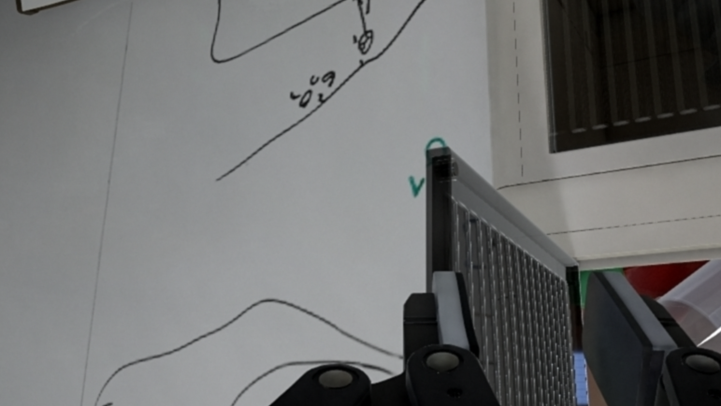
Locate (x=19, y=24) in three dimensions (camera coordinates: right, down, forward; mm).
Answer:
(-591, -309, 1298)

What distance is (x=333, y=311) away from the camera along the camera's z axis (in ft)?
2.688

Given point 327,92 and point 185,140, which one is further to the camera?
point 185,140

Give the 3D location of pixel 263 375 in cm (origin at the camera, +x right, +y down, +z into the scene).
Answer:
(-11.0, 19.7, 84.8)

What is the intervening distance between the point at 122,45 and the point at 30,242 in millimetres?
328

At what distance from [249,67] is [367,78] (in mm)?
191

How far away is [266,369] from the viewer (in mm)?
848

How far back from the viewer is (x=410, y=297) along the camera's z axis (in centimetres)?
15.9

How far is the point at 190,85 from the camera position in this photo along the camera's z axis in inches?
40.64

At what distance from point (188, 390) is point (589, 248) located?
0.643 m

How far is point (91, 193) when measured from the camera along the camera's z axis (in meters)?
1.085

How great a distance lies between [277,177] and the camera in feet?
2.983

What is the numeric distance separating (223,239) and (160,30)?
36.4cm

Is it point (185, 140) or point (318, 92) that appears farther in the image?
point (185, 140)

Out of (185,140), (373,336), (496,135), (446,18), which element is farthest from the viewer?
(185,140)

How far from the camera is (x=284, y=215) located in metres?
0.888

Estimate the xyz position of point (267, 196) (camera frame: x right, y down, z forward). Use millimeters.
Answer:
(-113, -8, 909)

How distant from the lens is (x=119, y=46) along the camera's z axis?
113.7 centimetres

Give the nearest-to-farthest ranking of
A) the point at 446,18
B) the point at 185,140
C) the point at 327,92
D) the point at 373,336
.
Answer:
1. the point at 373,336
2. the point at 446,18
3. the point at 327,92
4. the point at 185,140

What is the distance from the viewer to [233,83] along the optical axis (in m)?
0.989

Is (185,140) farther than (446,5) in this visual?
Yes

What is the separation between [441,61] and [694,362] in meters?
0.729

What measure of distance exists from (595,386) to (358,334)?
1.028 ft
